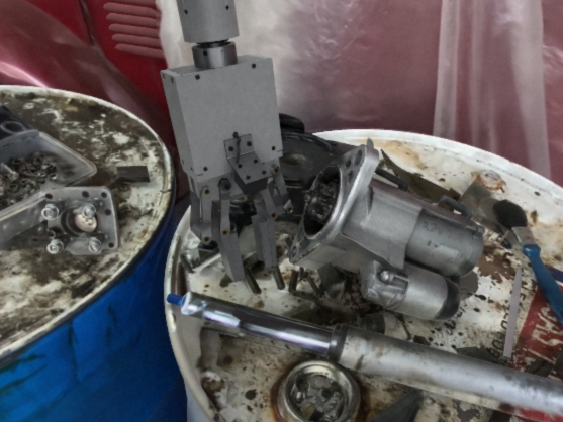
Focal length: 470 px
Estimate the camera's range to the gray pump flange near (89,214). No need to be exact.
Around 20 inches.
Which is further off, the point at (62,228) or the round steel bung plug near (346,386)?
The point at (62,228).
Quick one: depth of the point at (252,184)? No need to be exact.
Around 17 inches.
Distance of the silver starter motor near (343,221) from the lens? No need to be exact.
Around 17 inches.
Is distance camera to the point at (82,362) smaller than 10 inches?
Nope.
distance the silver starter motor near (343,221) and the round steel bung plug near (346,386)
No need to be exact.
Around 6 inches.
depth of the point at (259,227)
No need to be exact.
Around 20 inches.
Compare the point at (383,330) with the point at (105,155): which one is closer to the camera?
The point at (383,330).
